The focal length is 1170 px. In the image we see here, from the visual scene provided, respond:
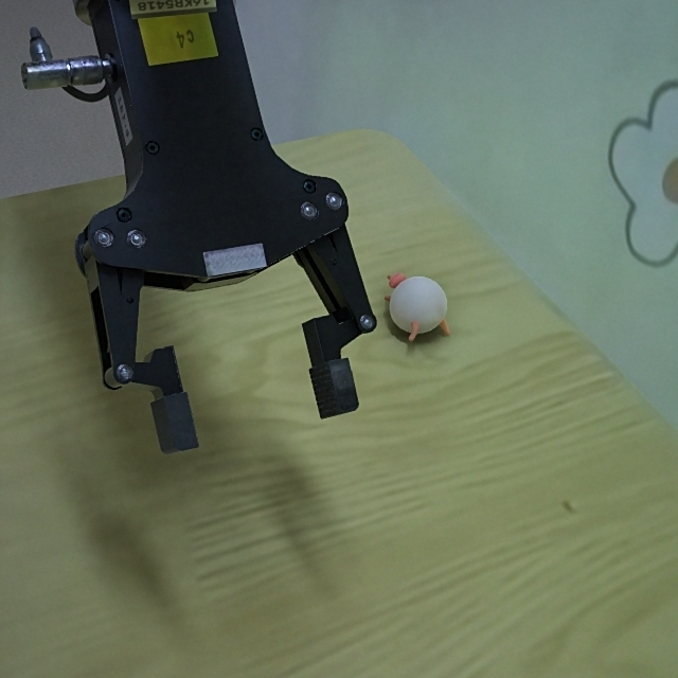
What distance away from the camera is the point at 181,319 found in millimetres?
546

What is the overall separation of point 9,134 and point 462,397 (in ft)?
5.019

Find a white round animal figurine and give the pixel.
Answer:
(429, 302)

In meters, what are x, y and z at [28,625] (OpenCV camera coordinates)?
(-0.111, 0.103, 0.418)

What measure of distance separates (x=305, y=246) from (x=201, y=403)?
0.424 ft

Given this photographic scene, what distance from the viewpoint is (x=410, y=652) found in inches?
17.03

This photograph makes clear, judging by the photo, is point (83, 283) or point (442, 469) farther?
point (83, 283)

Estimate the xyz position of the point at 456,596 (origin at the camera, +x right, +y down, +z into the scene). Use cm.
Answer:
(4.5, 10.0, 45.4)

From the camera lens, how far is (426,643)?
0.436 metres

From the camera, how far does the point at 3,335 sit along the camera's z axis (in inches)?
20.56

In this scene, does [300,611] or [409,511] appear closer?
[300,611]

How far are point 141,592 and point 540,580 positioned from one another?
0.157m

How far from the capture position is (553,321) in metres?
0.584

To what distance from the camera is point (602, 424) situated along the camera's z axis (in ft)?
1.756

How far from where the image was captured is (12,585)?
0.429m

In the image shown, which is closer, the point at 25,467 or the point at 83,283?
the point at 25,467

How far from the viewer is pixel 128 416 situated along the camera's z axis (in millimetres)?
497

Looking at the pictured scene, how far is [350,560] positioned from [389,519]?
0.091 feet
